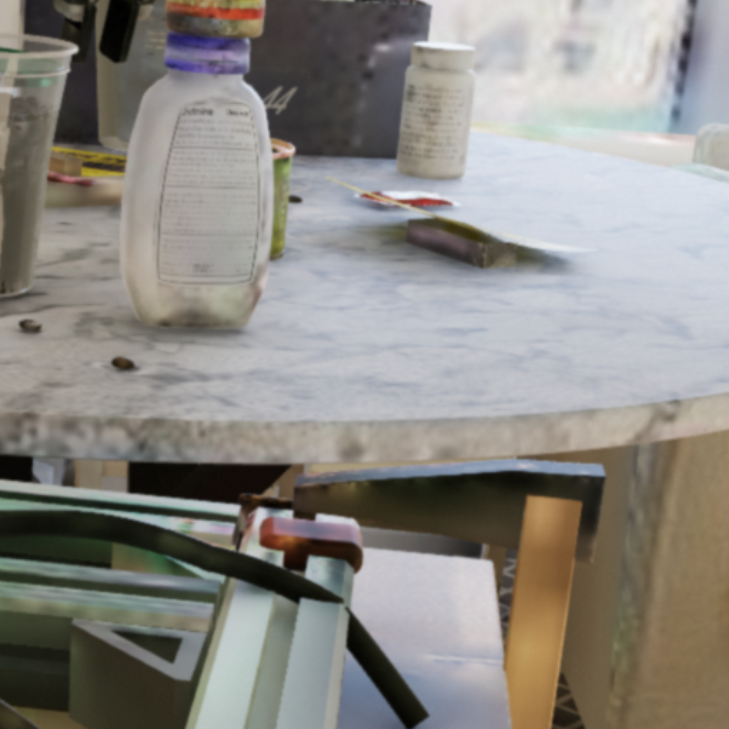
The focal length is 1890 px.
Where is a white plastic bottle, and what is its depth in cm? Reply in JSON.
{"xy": [200, 161], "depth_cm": 87.8}
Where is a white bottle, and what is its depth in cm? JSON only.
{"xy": [431, 136], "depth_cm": 136.8}
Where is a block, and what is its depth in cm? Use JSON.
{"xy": [447, 237], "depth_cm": 111.0}
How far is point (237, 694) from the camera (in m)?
0.499
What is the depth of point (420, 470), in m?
0.610
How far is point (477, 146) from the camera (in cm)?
156.5
